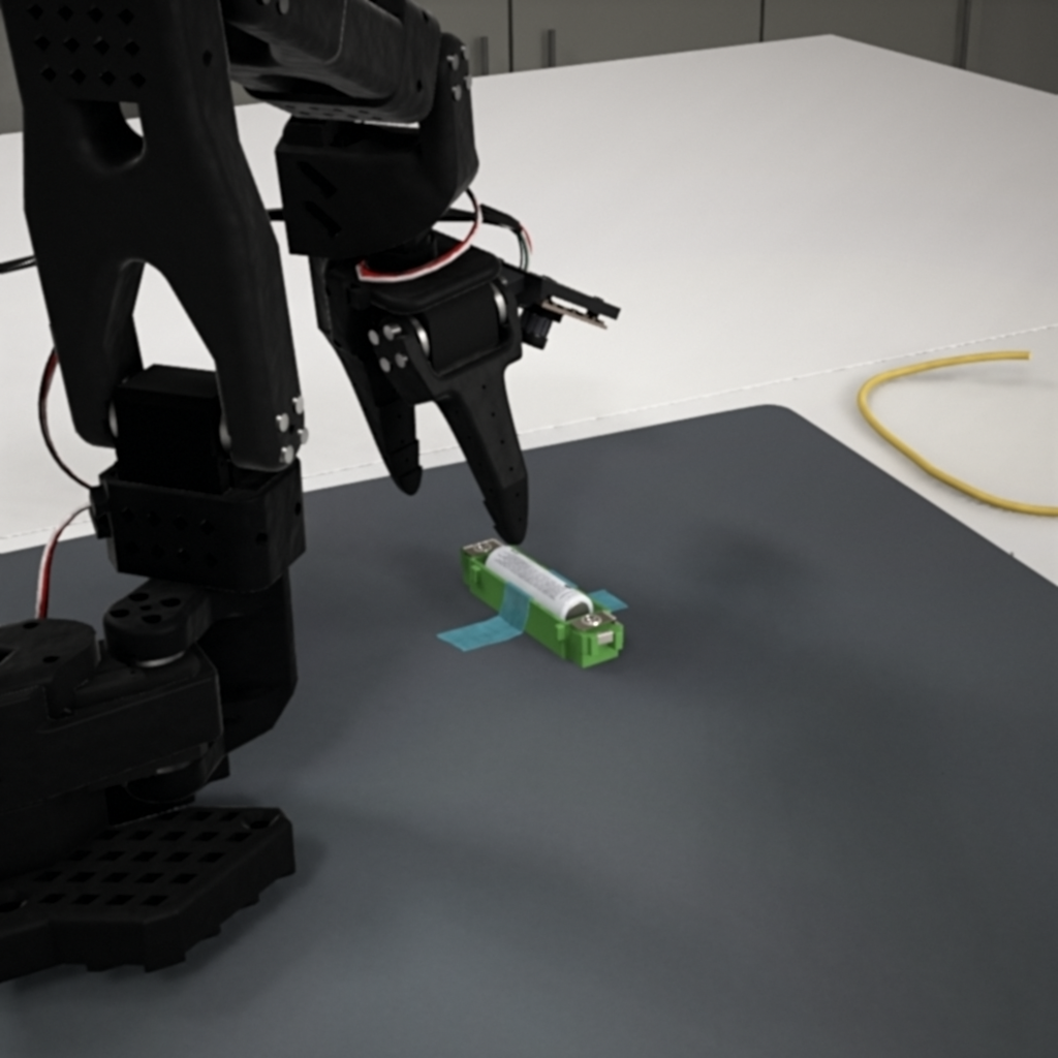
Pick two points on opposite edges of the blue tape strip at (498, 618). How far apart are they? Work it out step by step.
True size ≈ 3.1 cm
Opposite edges: (459, 648), (530, 595)
Apparent size = √((530 − 459)² + (648 − 595)²) = 89 px
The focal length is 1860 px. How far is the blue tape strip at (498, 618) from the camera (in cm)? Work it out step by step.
Distance from the camera = focal length × true size ÷ apparent size = 1860 × 3.1 ÷ 89 = 64.8 cm
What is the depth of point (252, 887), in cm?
50.3
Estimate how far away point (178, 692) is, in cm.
49.7
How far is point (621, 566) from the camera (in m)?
0.711
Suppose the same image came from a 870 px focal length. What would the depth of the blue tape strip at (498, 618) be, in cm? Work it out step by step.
Distance from the camera = focal length × true size ÷ apparent size = 870 × 3.1 ÷ 89 = 30.3 cm
